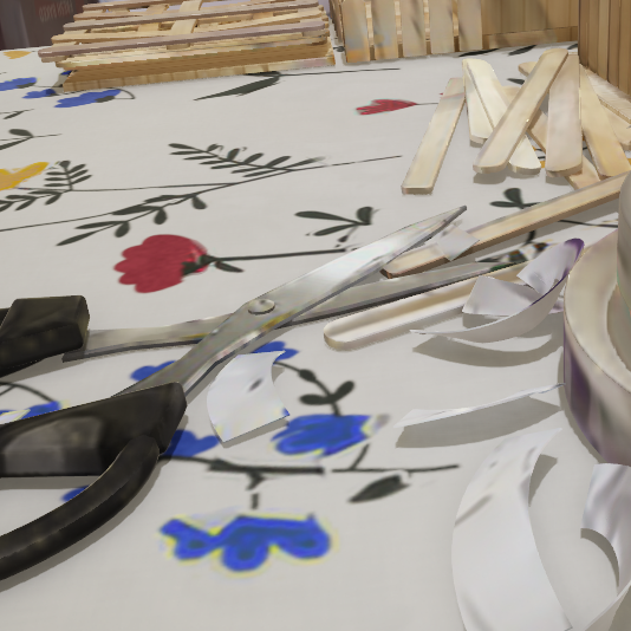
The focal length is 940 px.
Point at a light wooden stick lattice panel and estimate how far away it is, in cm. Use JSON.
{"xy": [72, 36], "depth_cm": 39.6}
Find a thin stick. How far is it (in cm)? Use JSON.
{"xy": [344, 338], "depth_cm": 17.9}
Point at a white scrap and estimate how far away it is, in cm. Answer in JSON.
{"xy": [551, 267], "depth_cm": 18.8}
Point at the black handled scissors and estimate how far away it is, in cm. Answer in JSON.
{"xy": [86, 447], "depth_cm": 14.6}
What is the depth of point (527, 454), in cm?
13.9
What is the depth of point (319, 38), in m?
0.378
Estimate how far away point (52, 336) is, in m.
0.179
